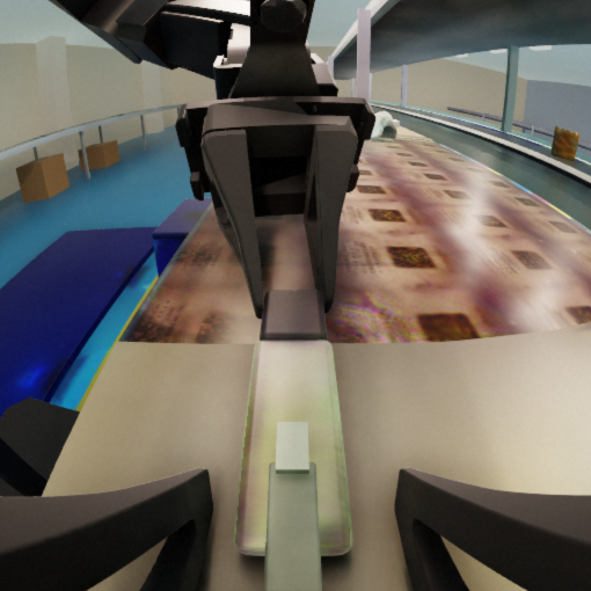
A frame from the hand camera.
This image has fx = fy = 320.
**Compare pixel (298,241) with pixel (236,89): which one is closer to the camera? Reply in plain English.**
Between pixel (298,241) and pixel (236,89), the lens is nearest to pixel (236,89).

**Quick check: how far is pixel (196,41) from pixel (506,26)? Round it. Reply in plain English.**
Measured point to point, pixel (196,41) and pixel (506,26) are 135 cm apart.

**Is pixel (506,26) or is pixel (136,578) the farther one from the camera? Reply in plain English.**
Out of pixel (506,26) and pixel (136,578), the one further from the camera is pixel (506,26).

